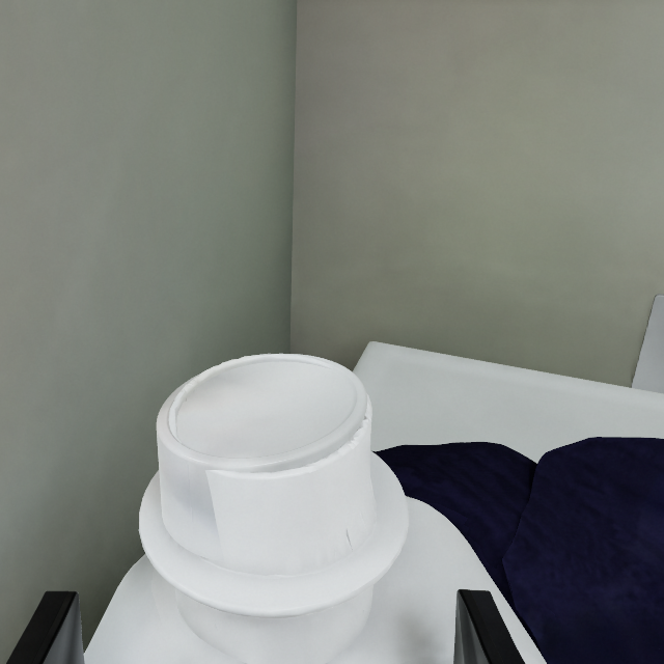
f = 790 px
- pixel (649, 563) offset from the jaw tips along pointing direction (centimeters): 18
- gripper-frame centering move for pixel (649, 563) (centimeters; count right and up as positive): (19, -10)
